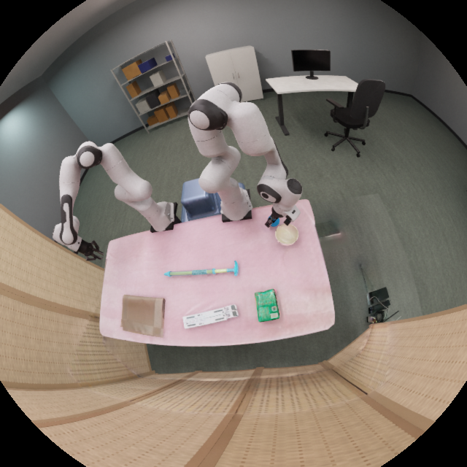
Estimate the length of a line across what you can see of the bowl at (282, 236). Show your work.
Actual size ~ 11.9 cm
Edges: (275, 234), (298, 234)
Size in pixels = 298 - 275 = 23 px
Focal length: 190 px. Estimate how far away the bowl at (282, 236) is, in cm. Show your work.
Distance = focal length * actual size / size in pixels = 190 * 11.9 / 23 = 98.3 cm
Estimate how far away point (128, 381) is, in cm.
98.8
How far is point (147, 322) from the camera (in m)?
0.902
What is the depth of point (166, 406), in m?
0.552
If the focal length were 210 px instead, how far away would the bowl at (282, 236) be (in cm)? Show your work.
Distance = focal length * actual size / size in pixels = 210 * 11.9 / 23 = 108.7 cm
